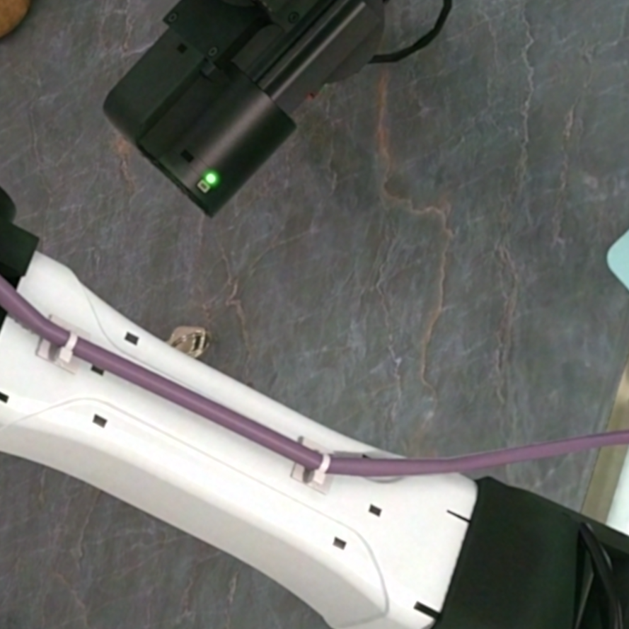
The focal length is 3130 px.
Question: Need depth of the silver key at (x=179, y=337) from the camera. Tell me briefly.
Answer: 1.54 metres or so.

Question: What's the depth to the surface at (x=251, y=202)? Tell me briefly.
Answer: That's 1.56 metres.

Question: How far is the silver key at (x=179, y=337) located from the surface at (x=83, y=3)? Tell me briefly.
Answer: Around 0.27 metres.

